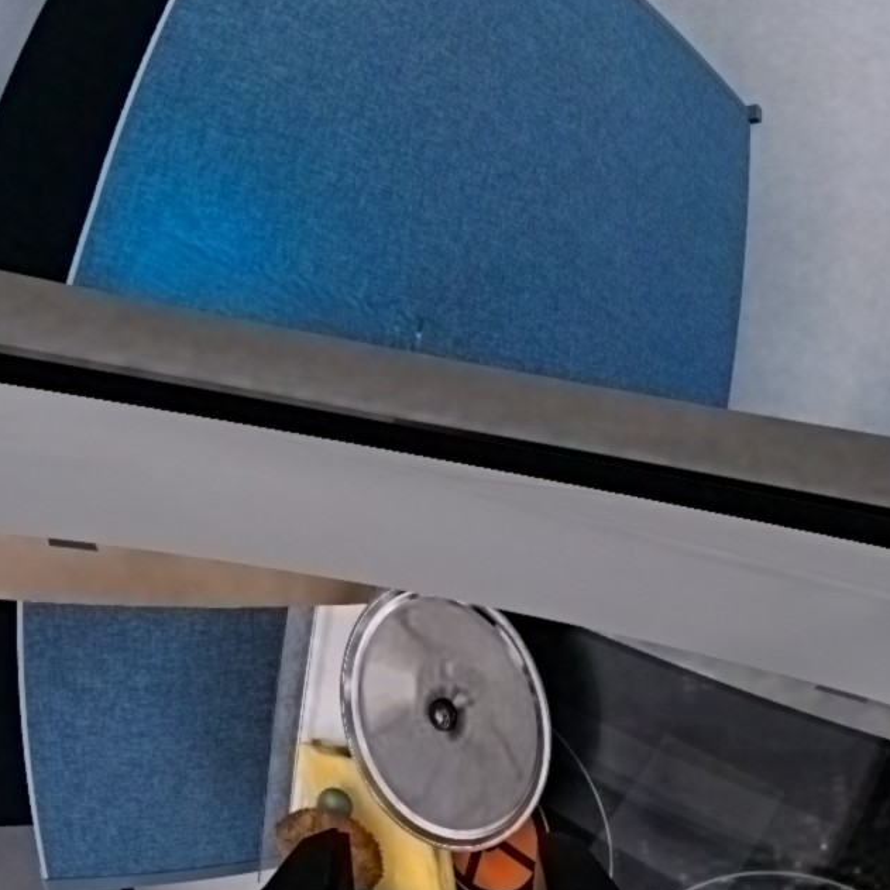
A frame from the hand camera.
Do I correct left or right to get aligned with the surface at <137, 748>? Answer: Left for the surface at <137, 748>.
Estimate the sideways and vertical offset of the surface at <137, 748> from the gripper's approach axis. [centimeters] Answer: Aligning the claw with the surface at <137, 748> in the gripper's frame takes 22.9 centimetres left and 11.4 centimetres down.
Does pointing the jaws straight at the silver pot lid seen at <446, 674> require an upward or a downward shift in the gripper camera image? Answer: Camera frame says up.
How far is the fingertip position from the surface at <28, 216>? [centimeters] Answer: I estimate 43.2 centimetres.
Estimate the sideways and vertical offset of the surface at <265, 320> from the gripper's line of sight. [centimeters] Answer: 12.3 centimetres left and 19.9 centimetres up should do it.
